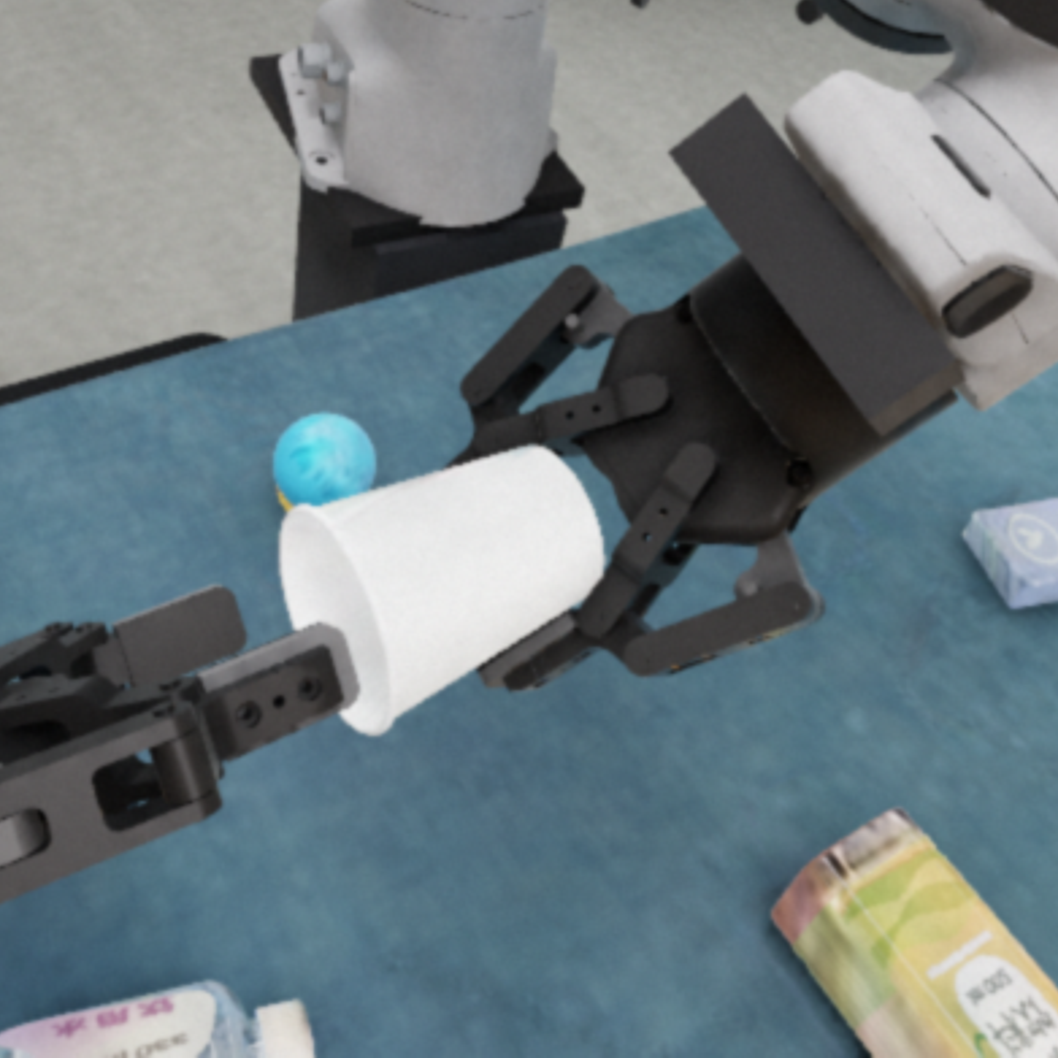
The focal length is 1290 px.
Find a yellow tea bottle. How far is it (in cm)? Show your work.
Pixel: (932, 937)
Edges: (863, 1043), (1001, 925)
Size in the image = √((1001 - 863)² + (1043 - 925)²) = 182 px
True size ≈ 7.2 cm
Depth = focal length × true size / size in the image = 1290 × 7.2 / 182 = 51.0 cm
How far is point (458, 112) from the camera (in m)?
0.790
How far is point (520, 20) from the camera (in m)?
0.762
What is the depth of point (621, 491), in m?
0.404
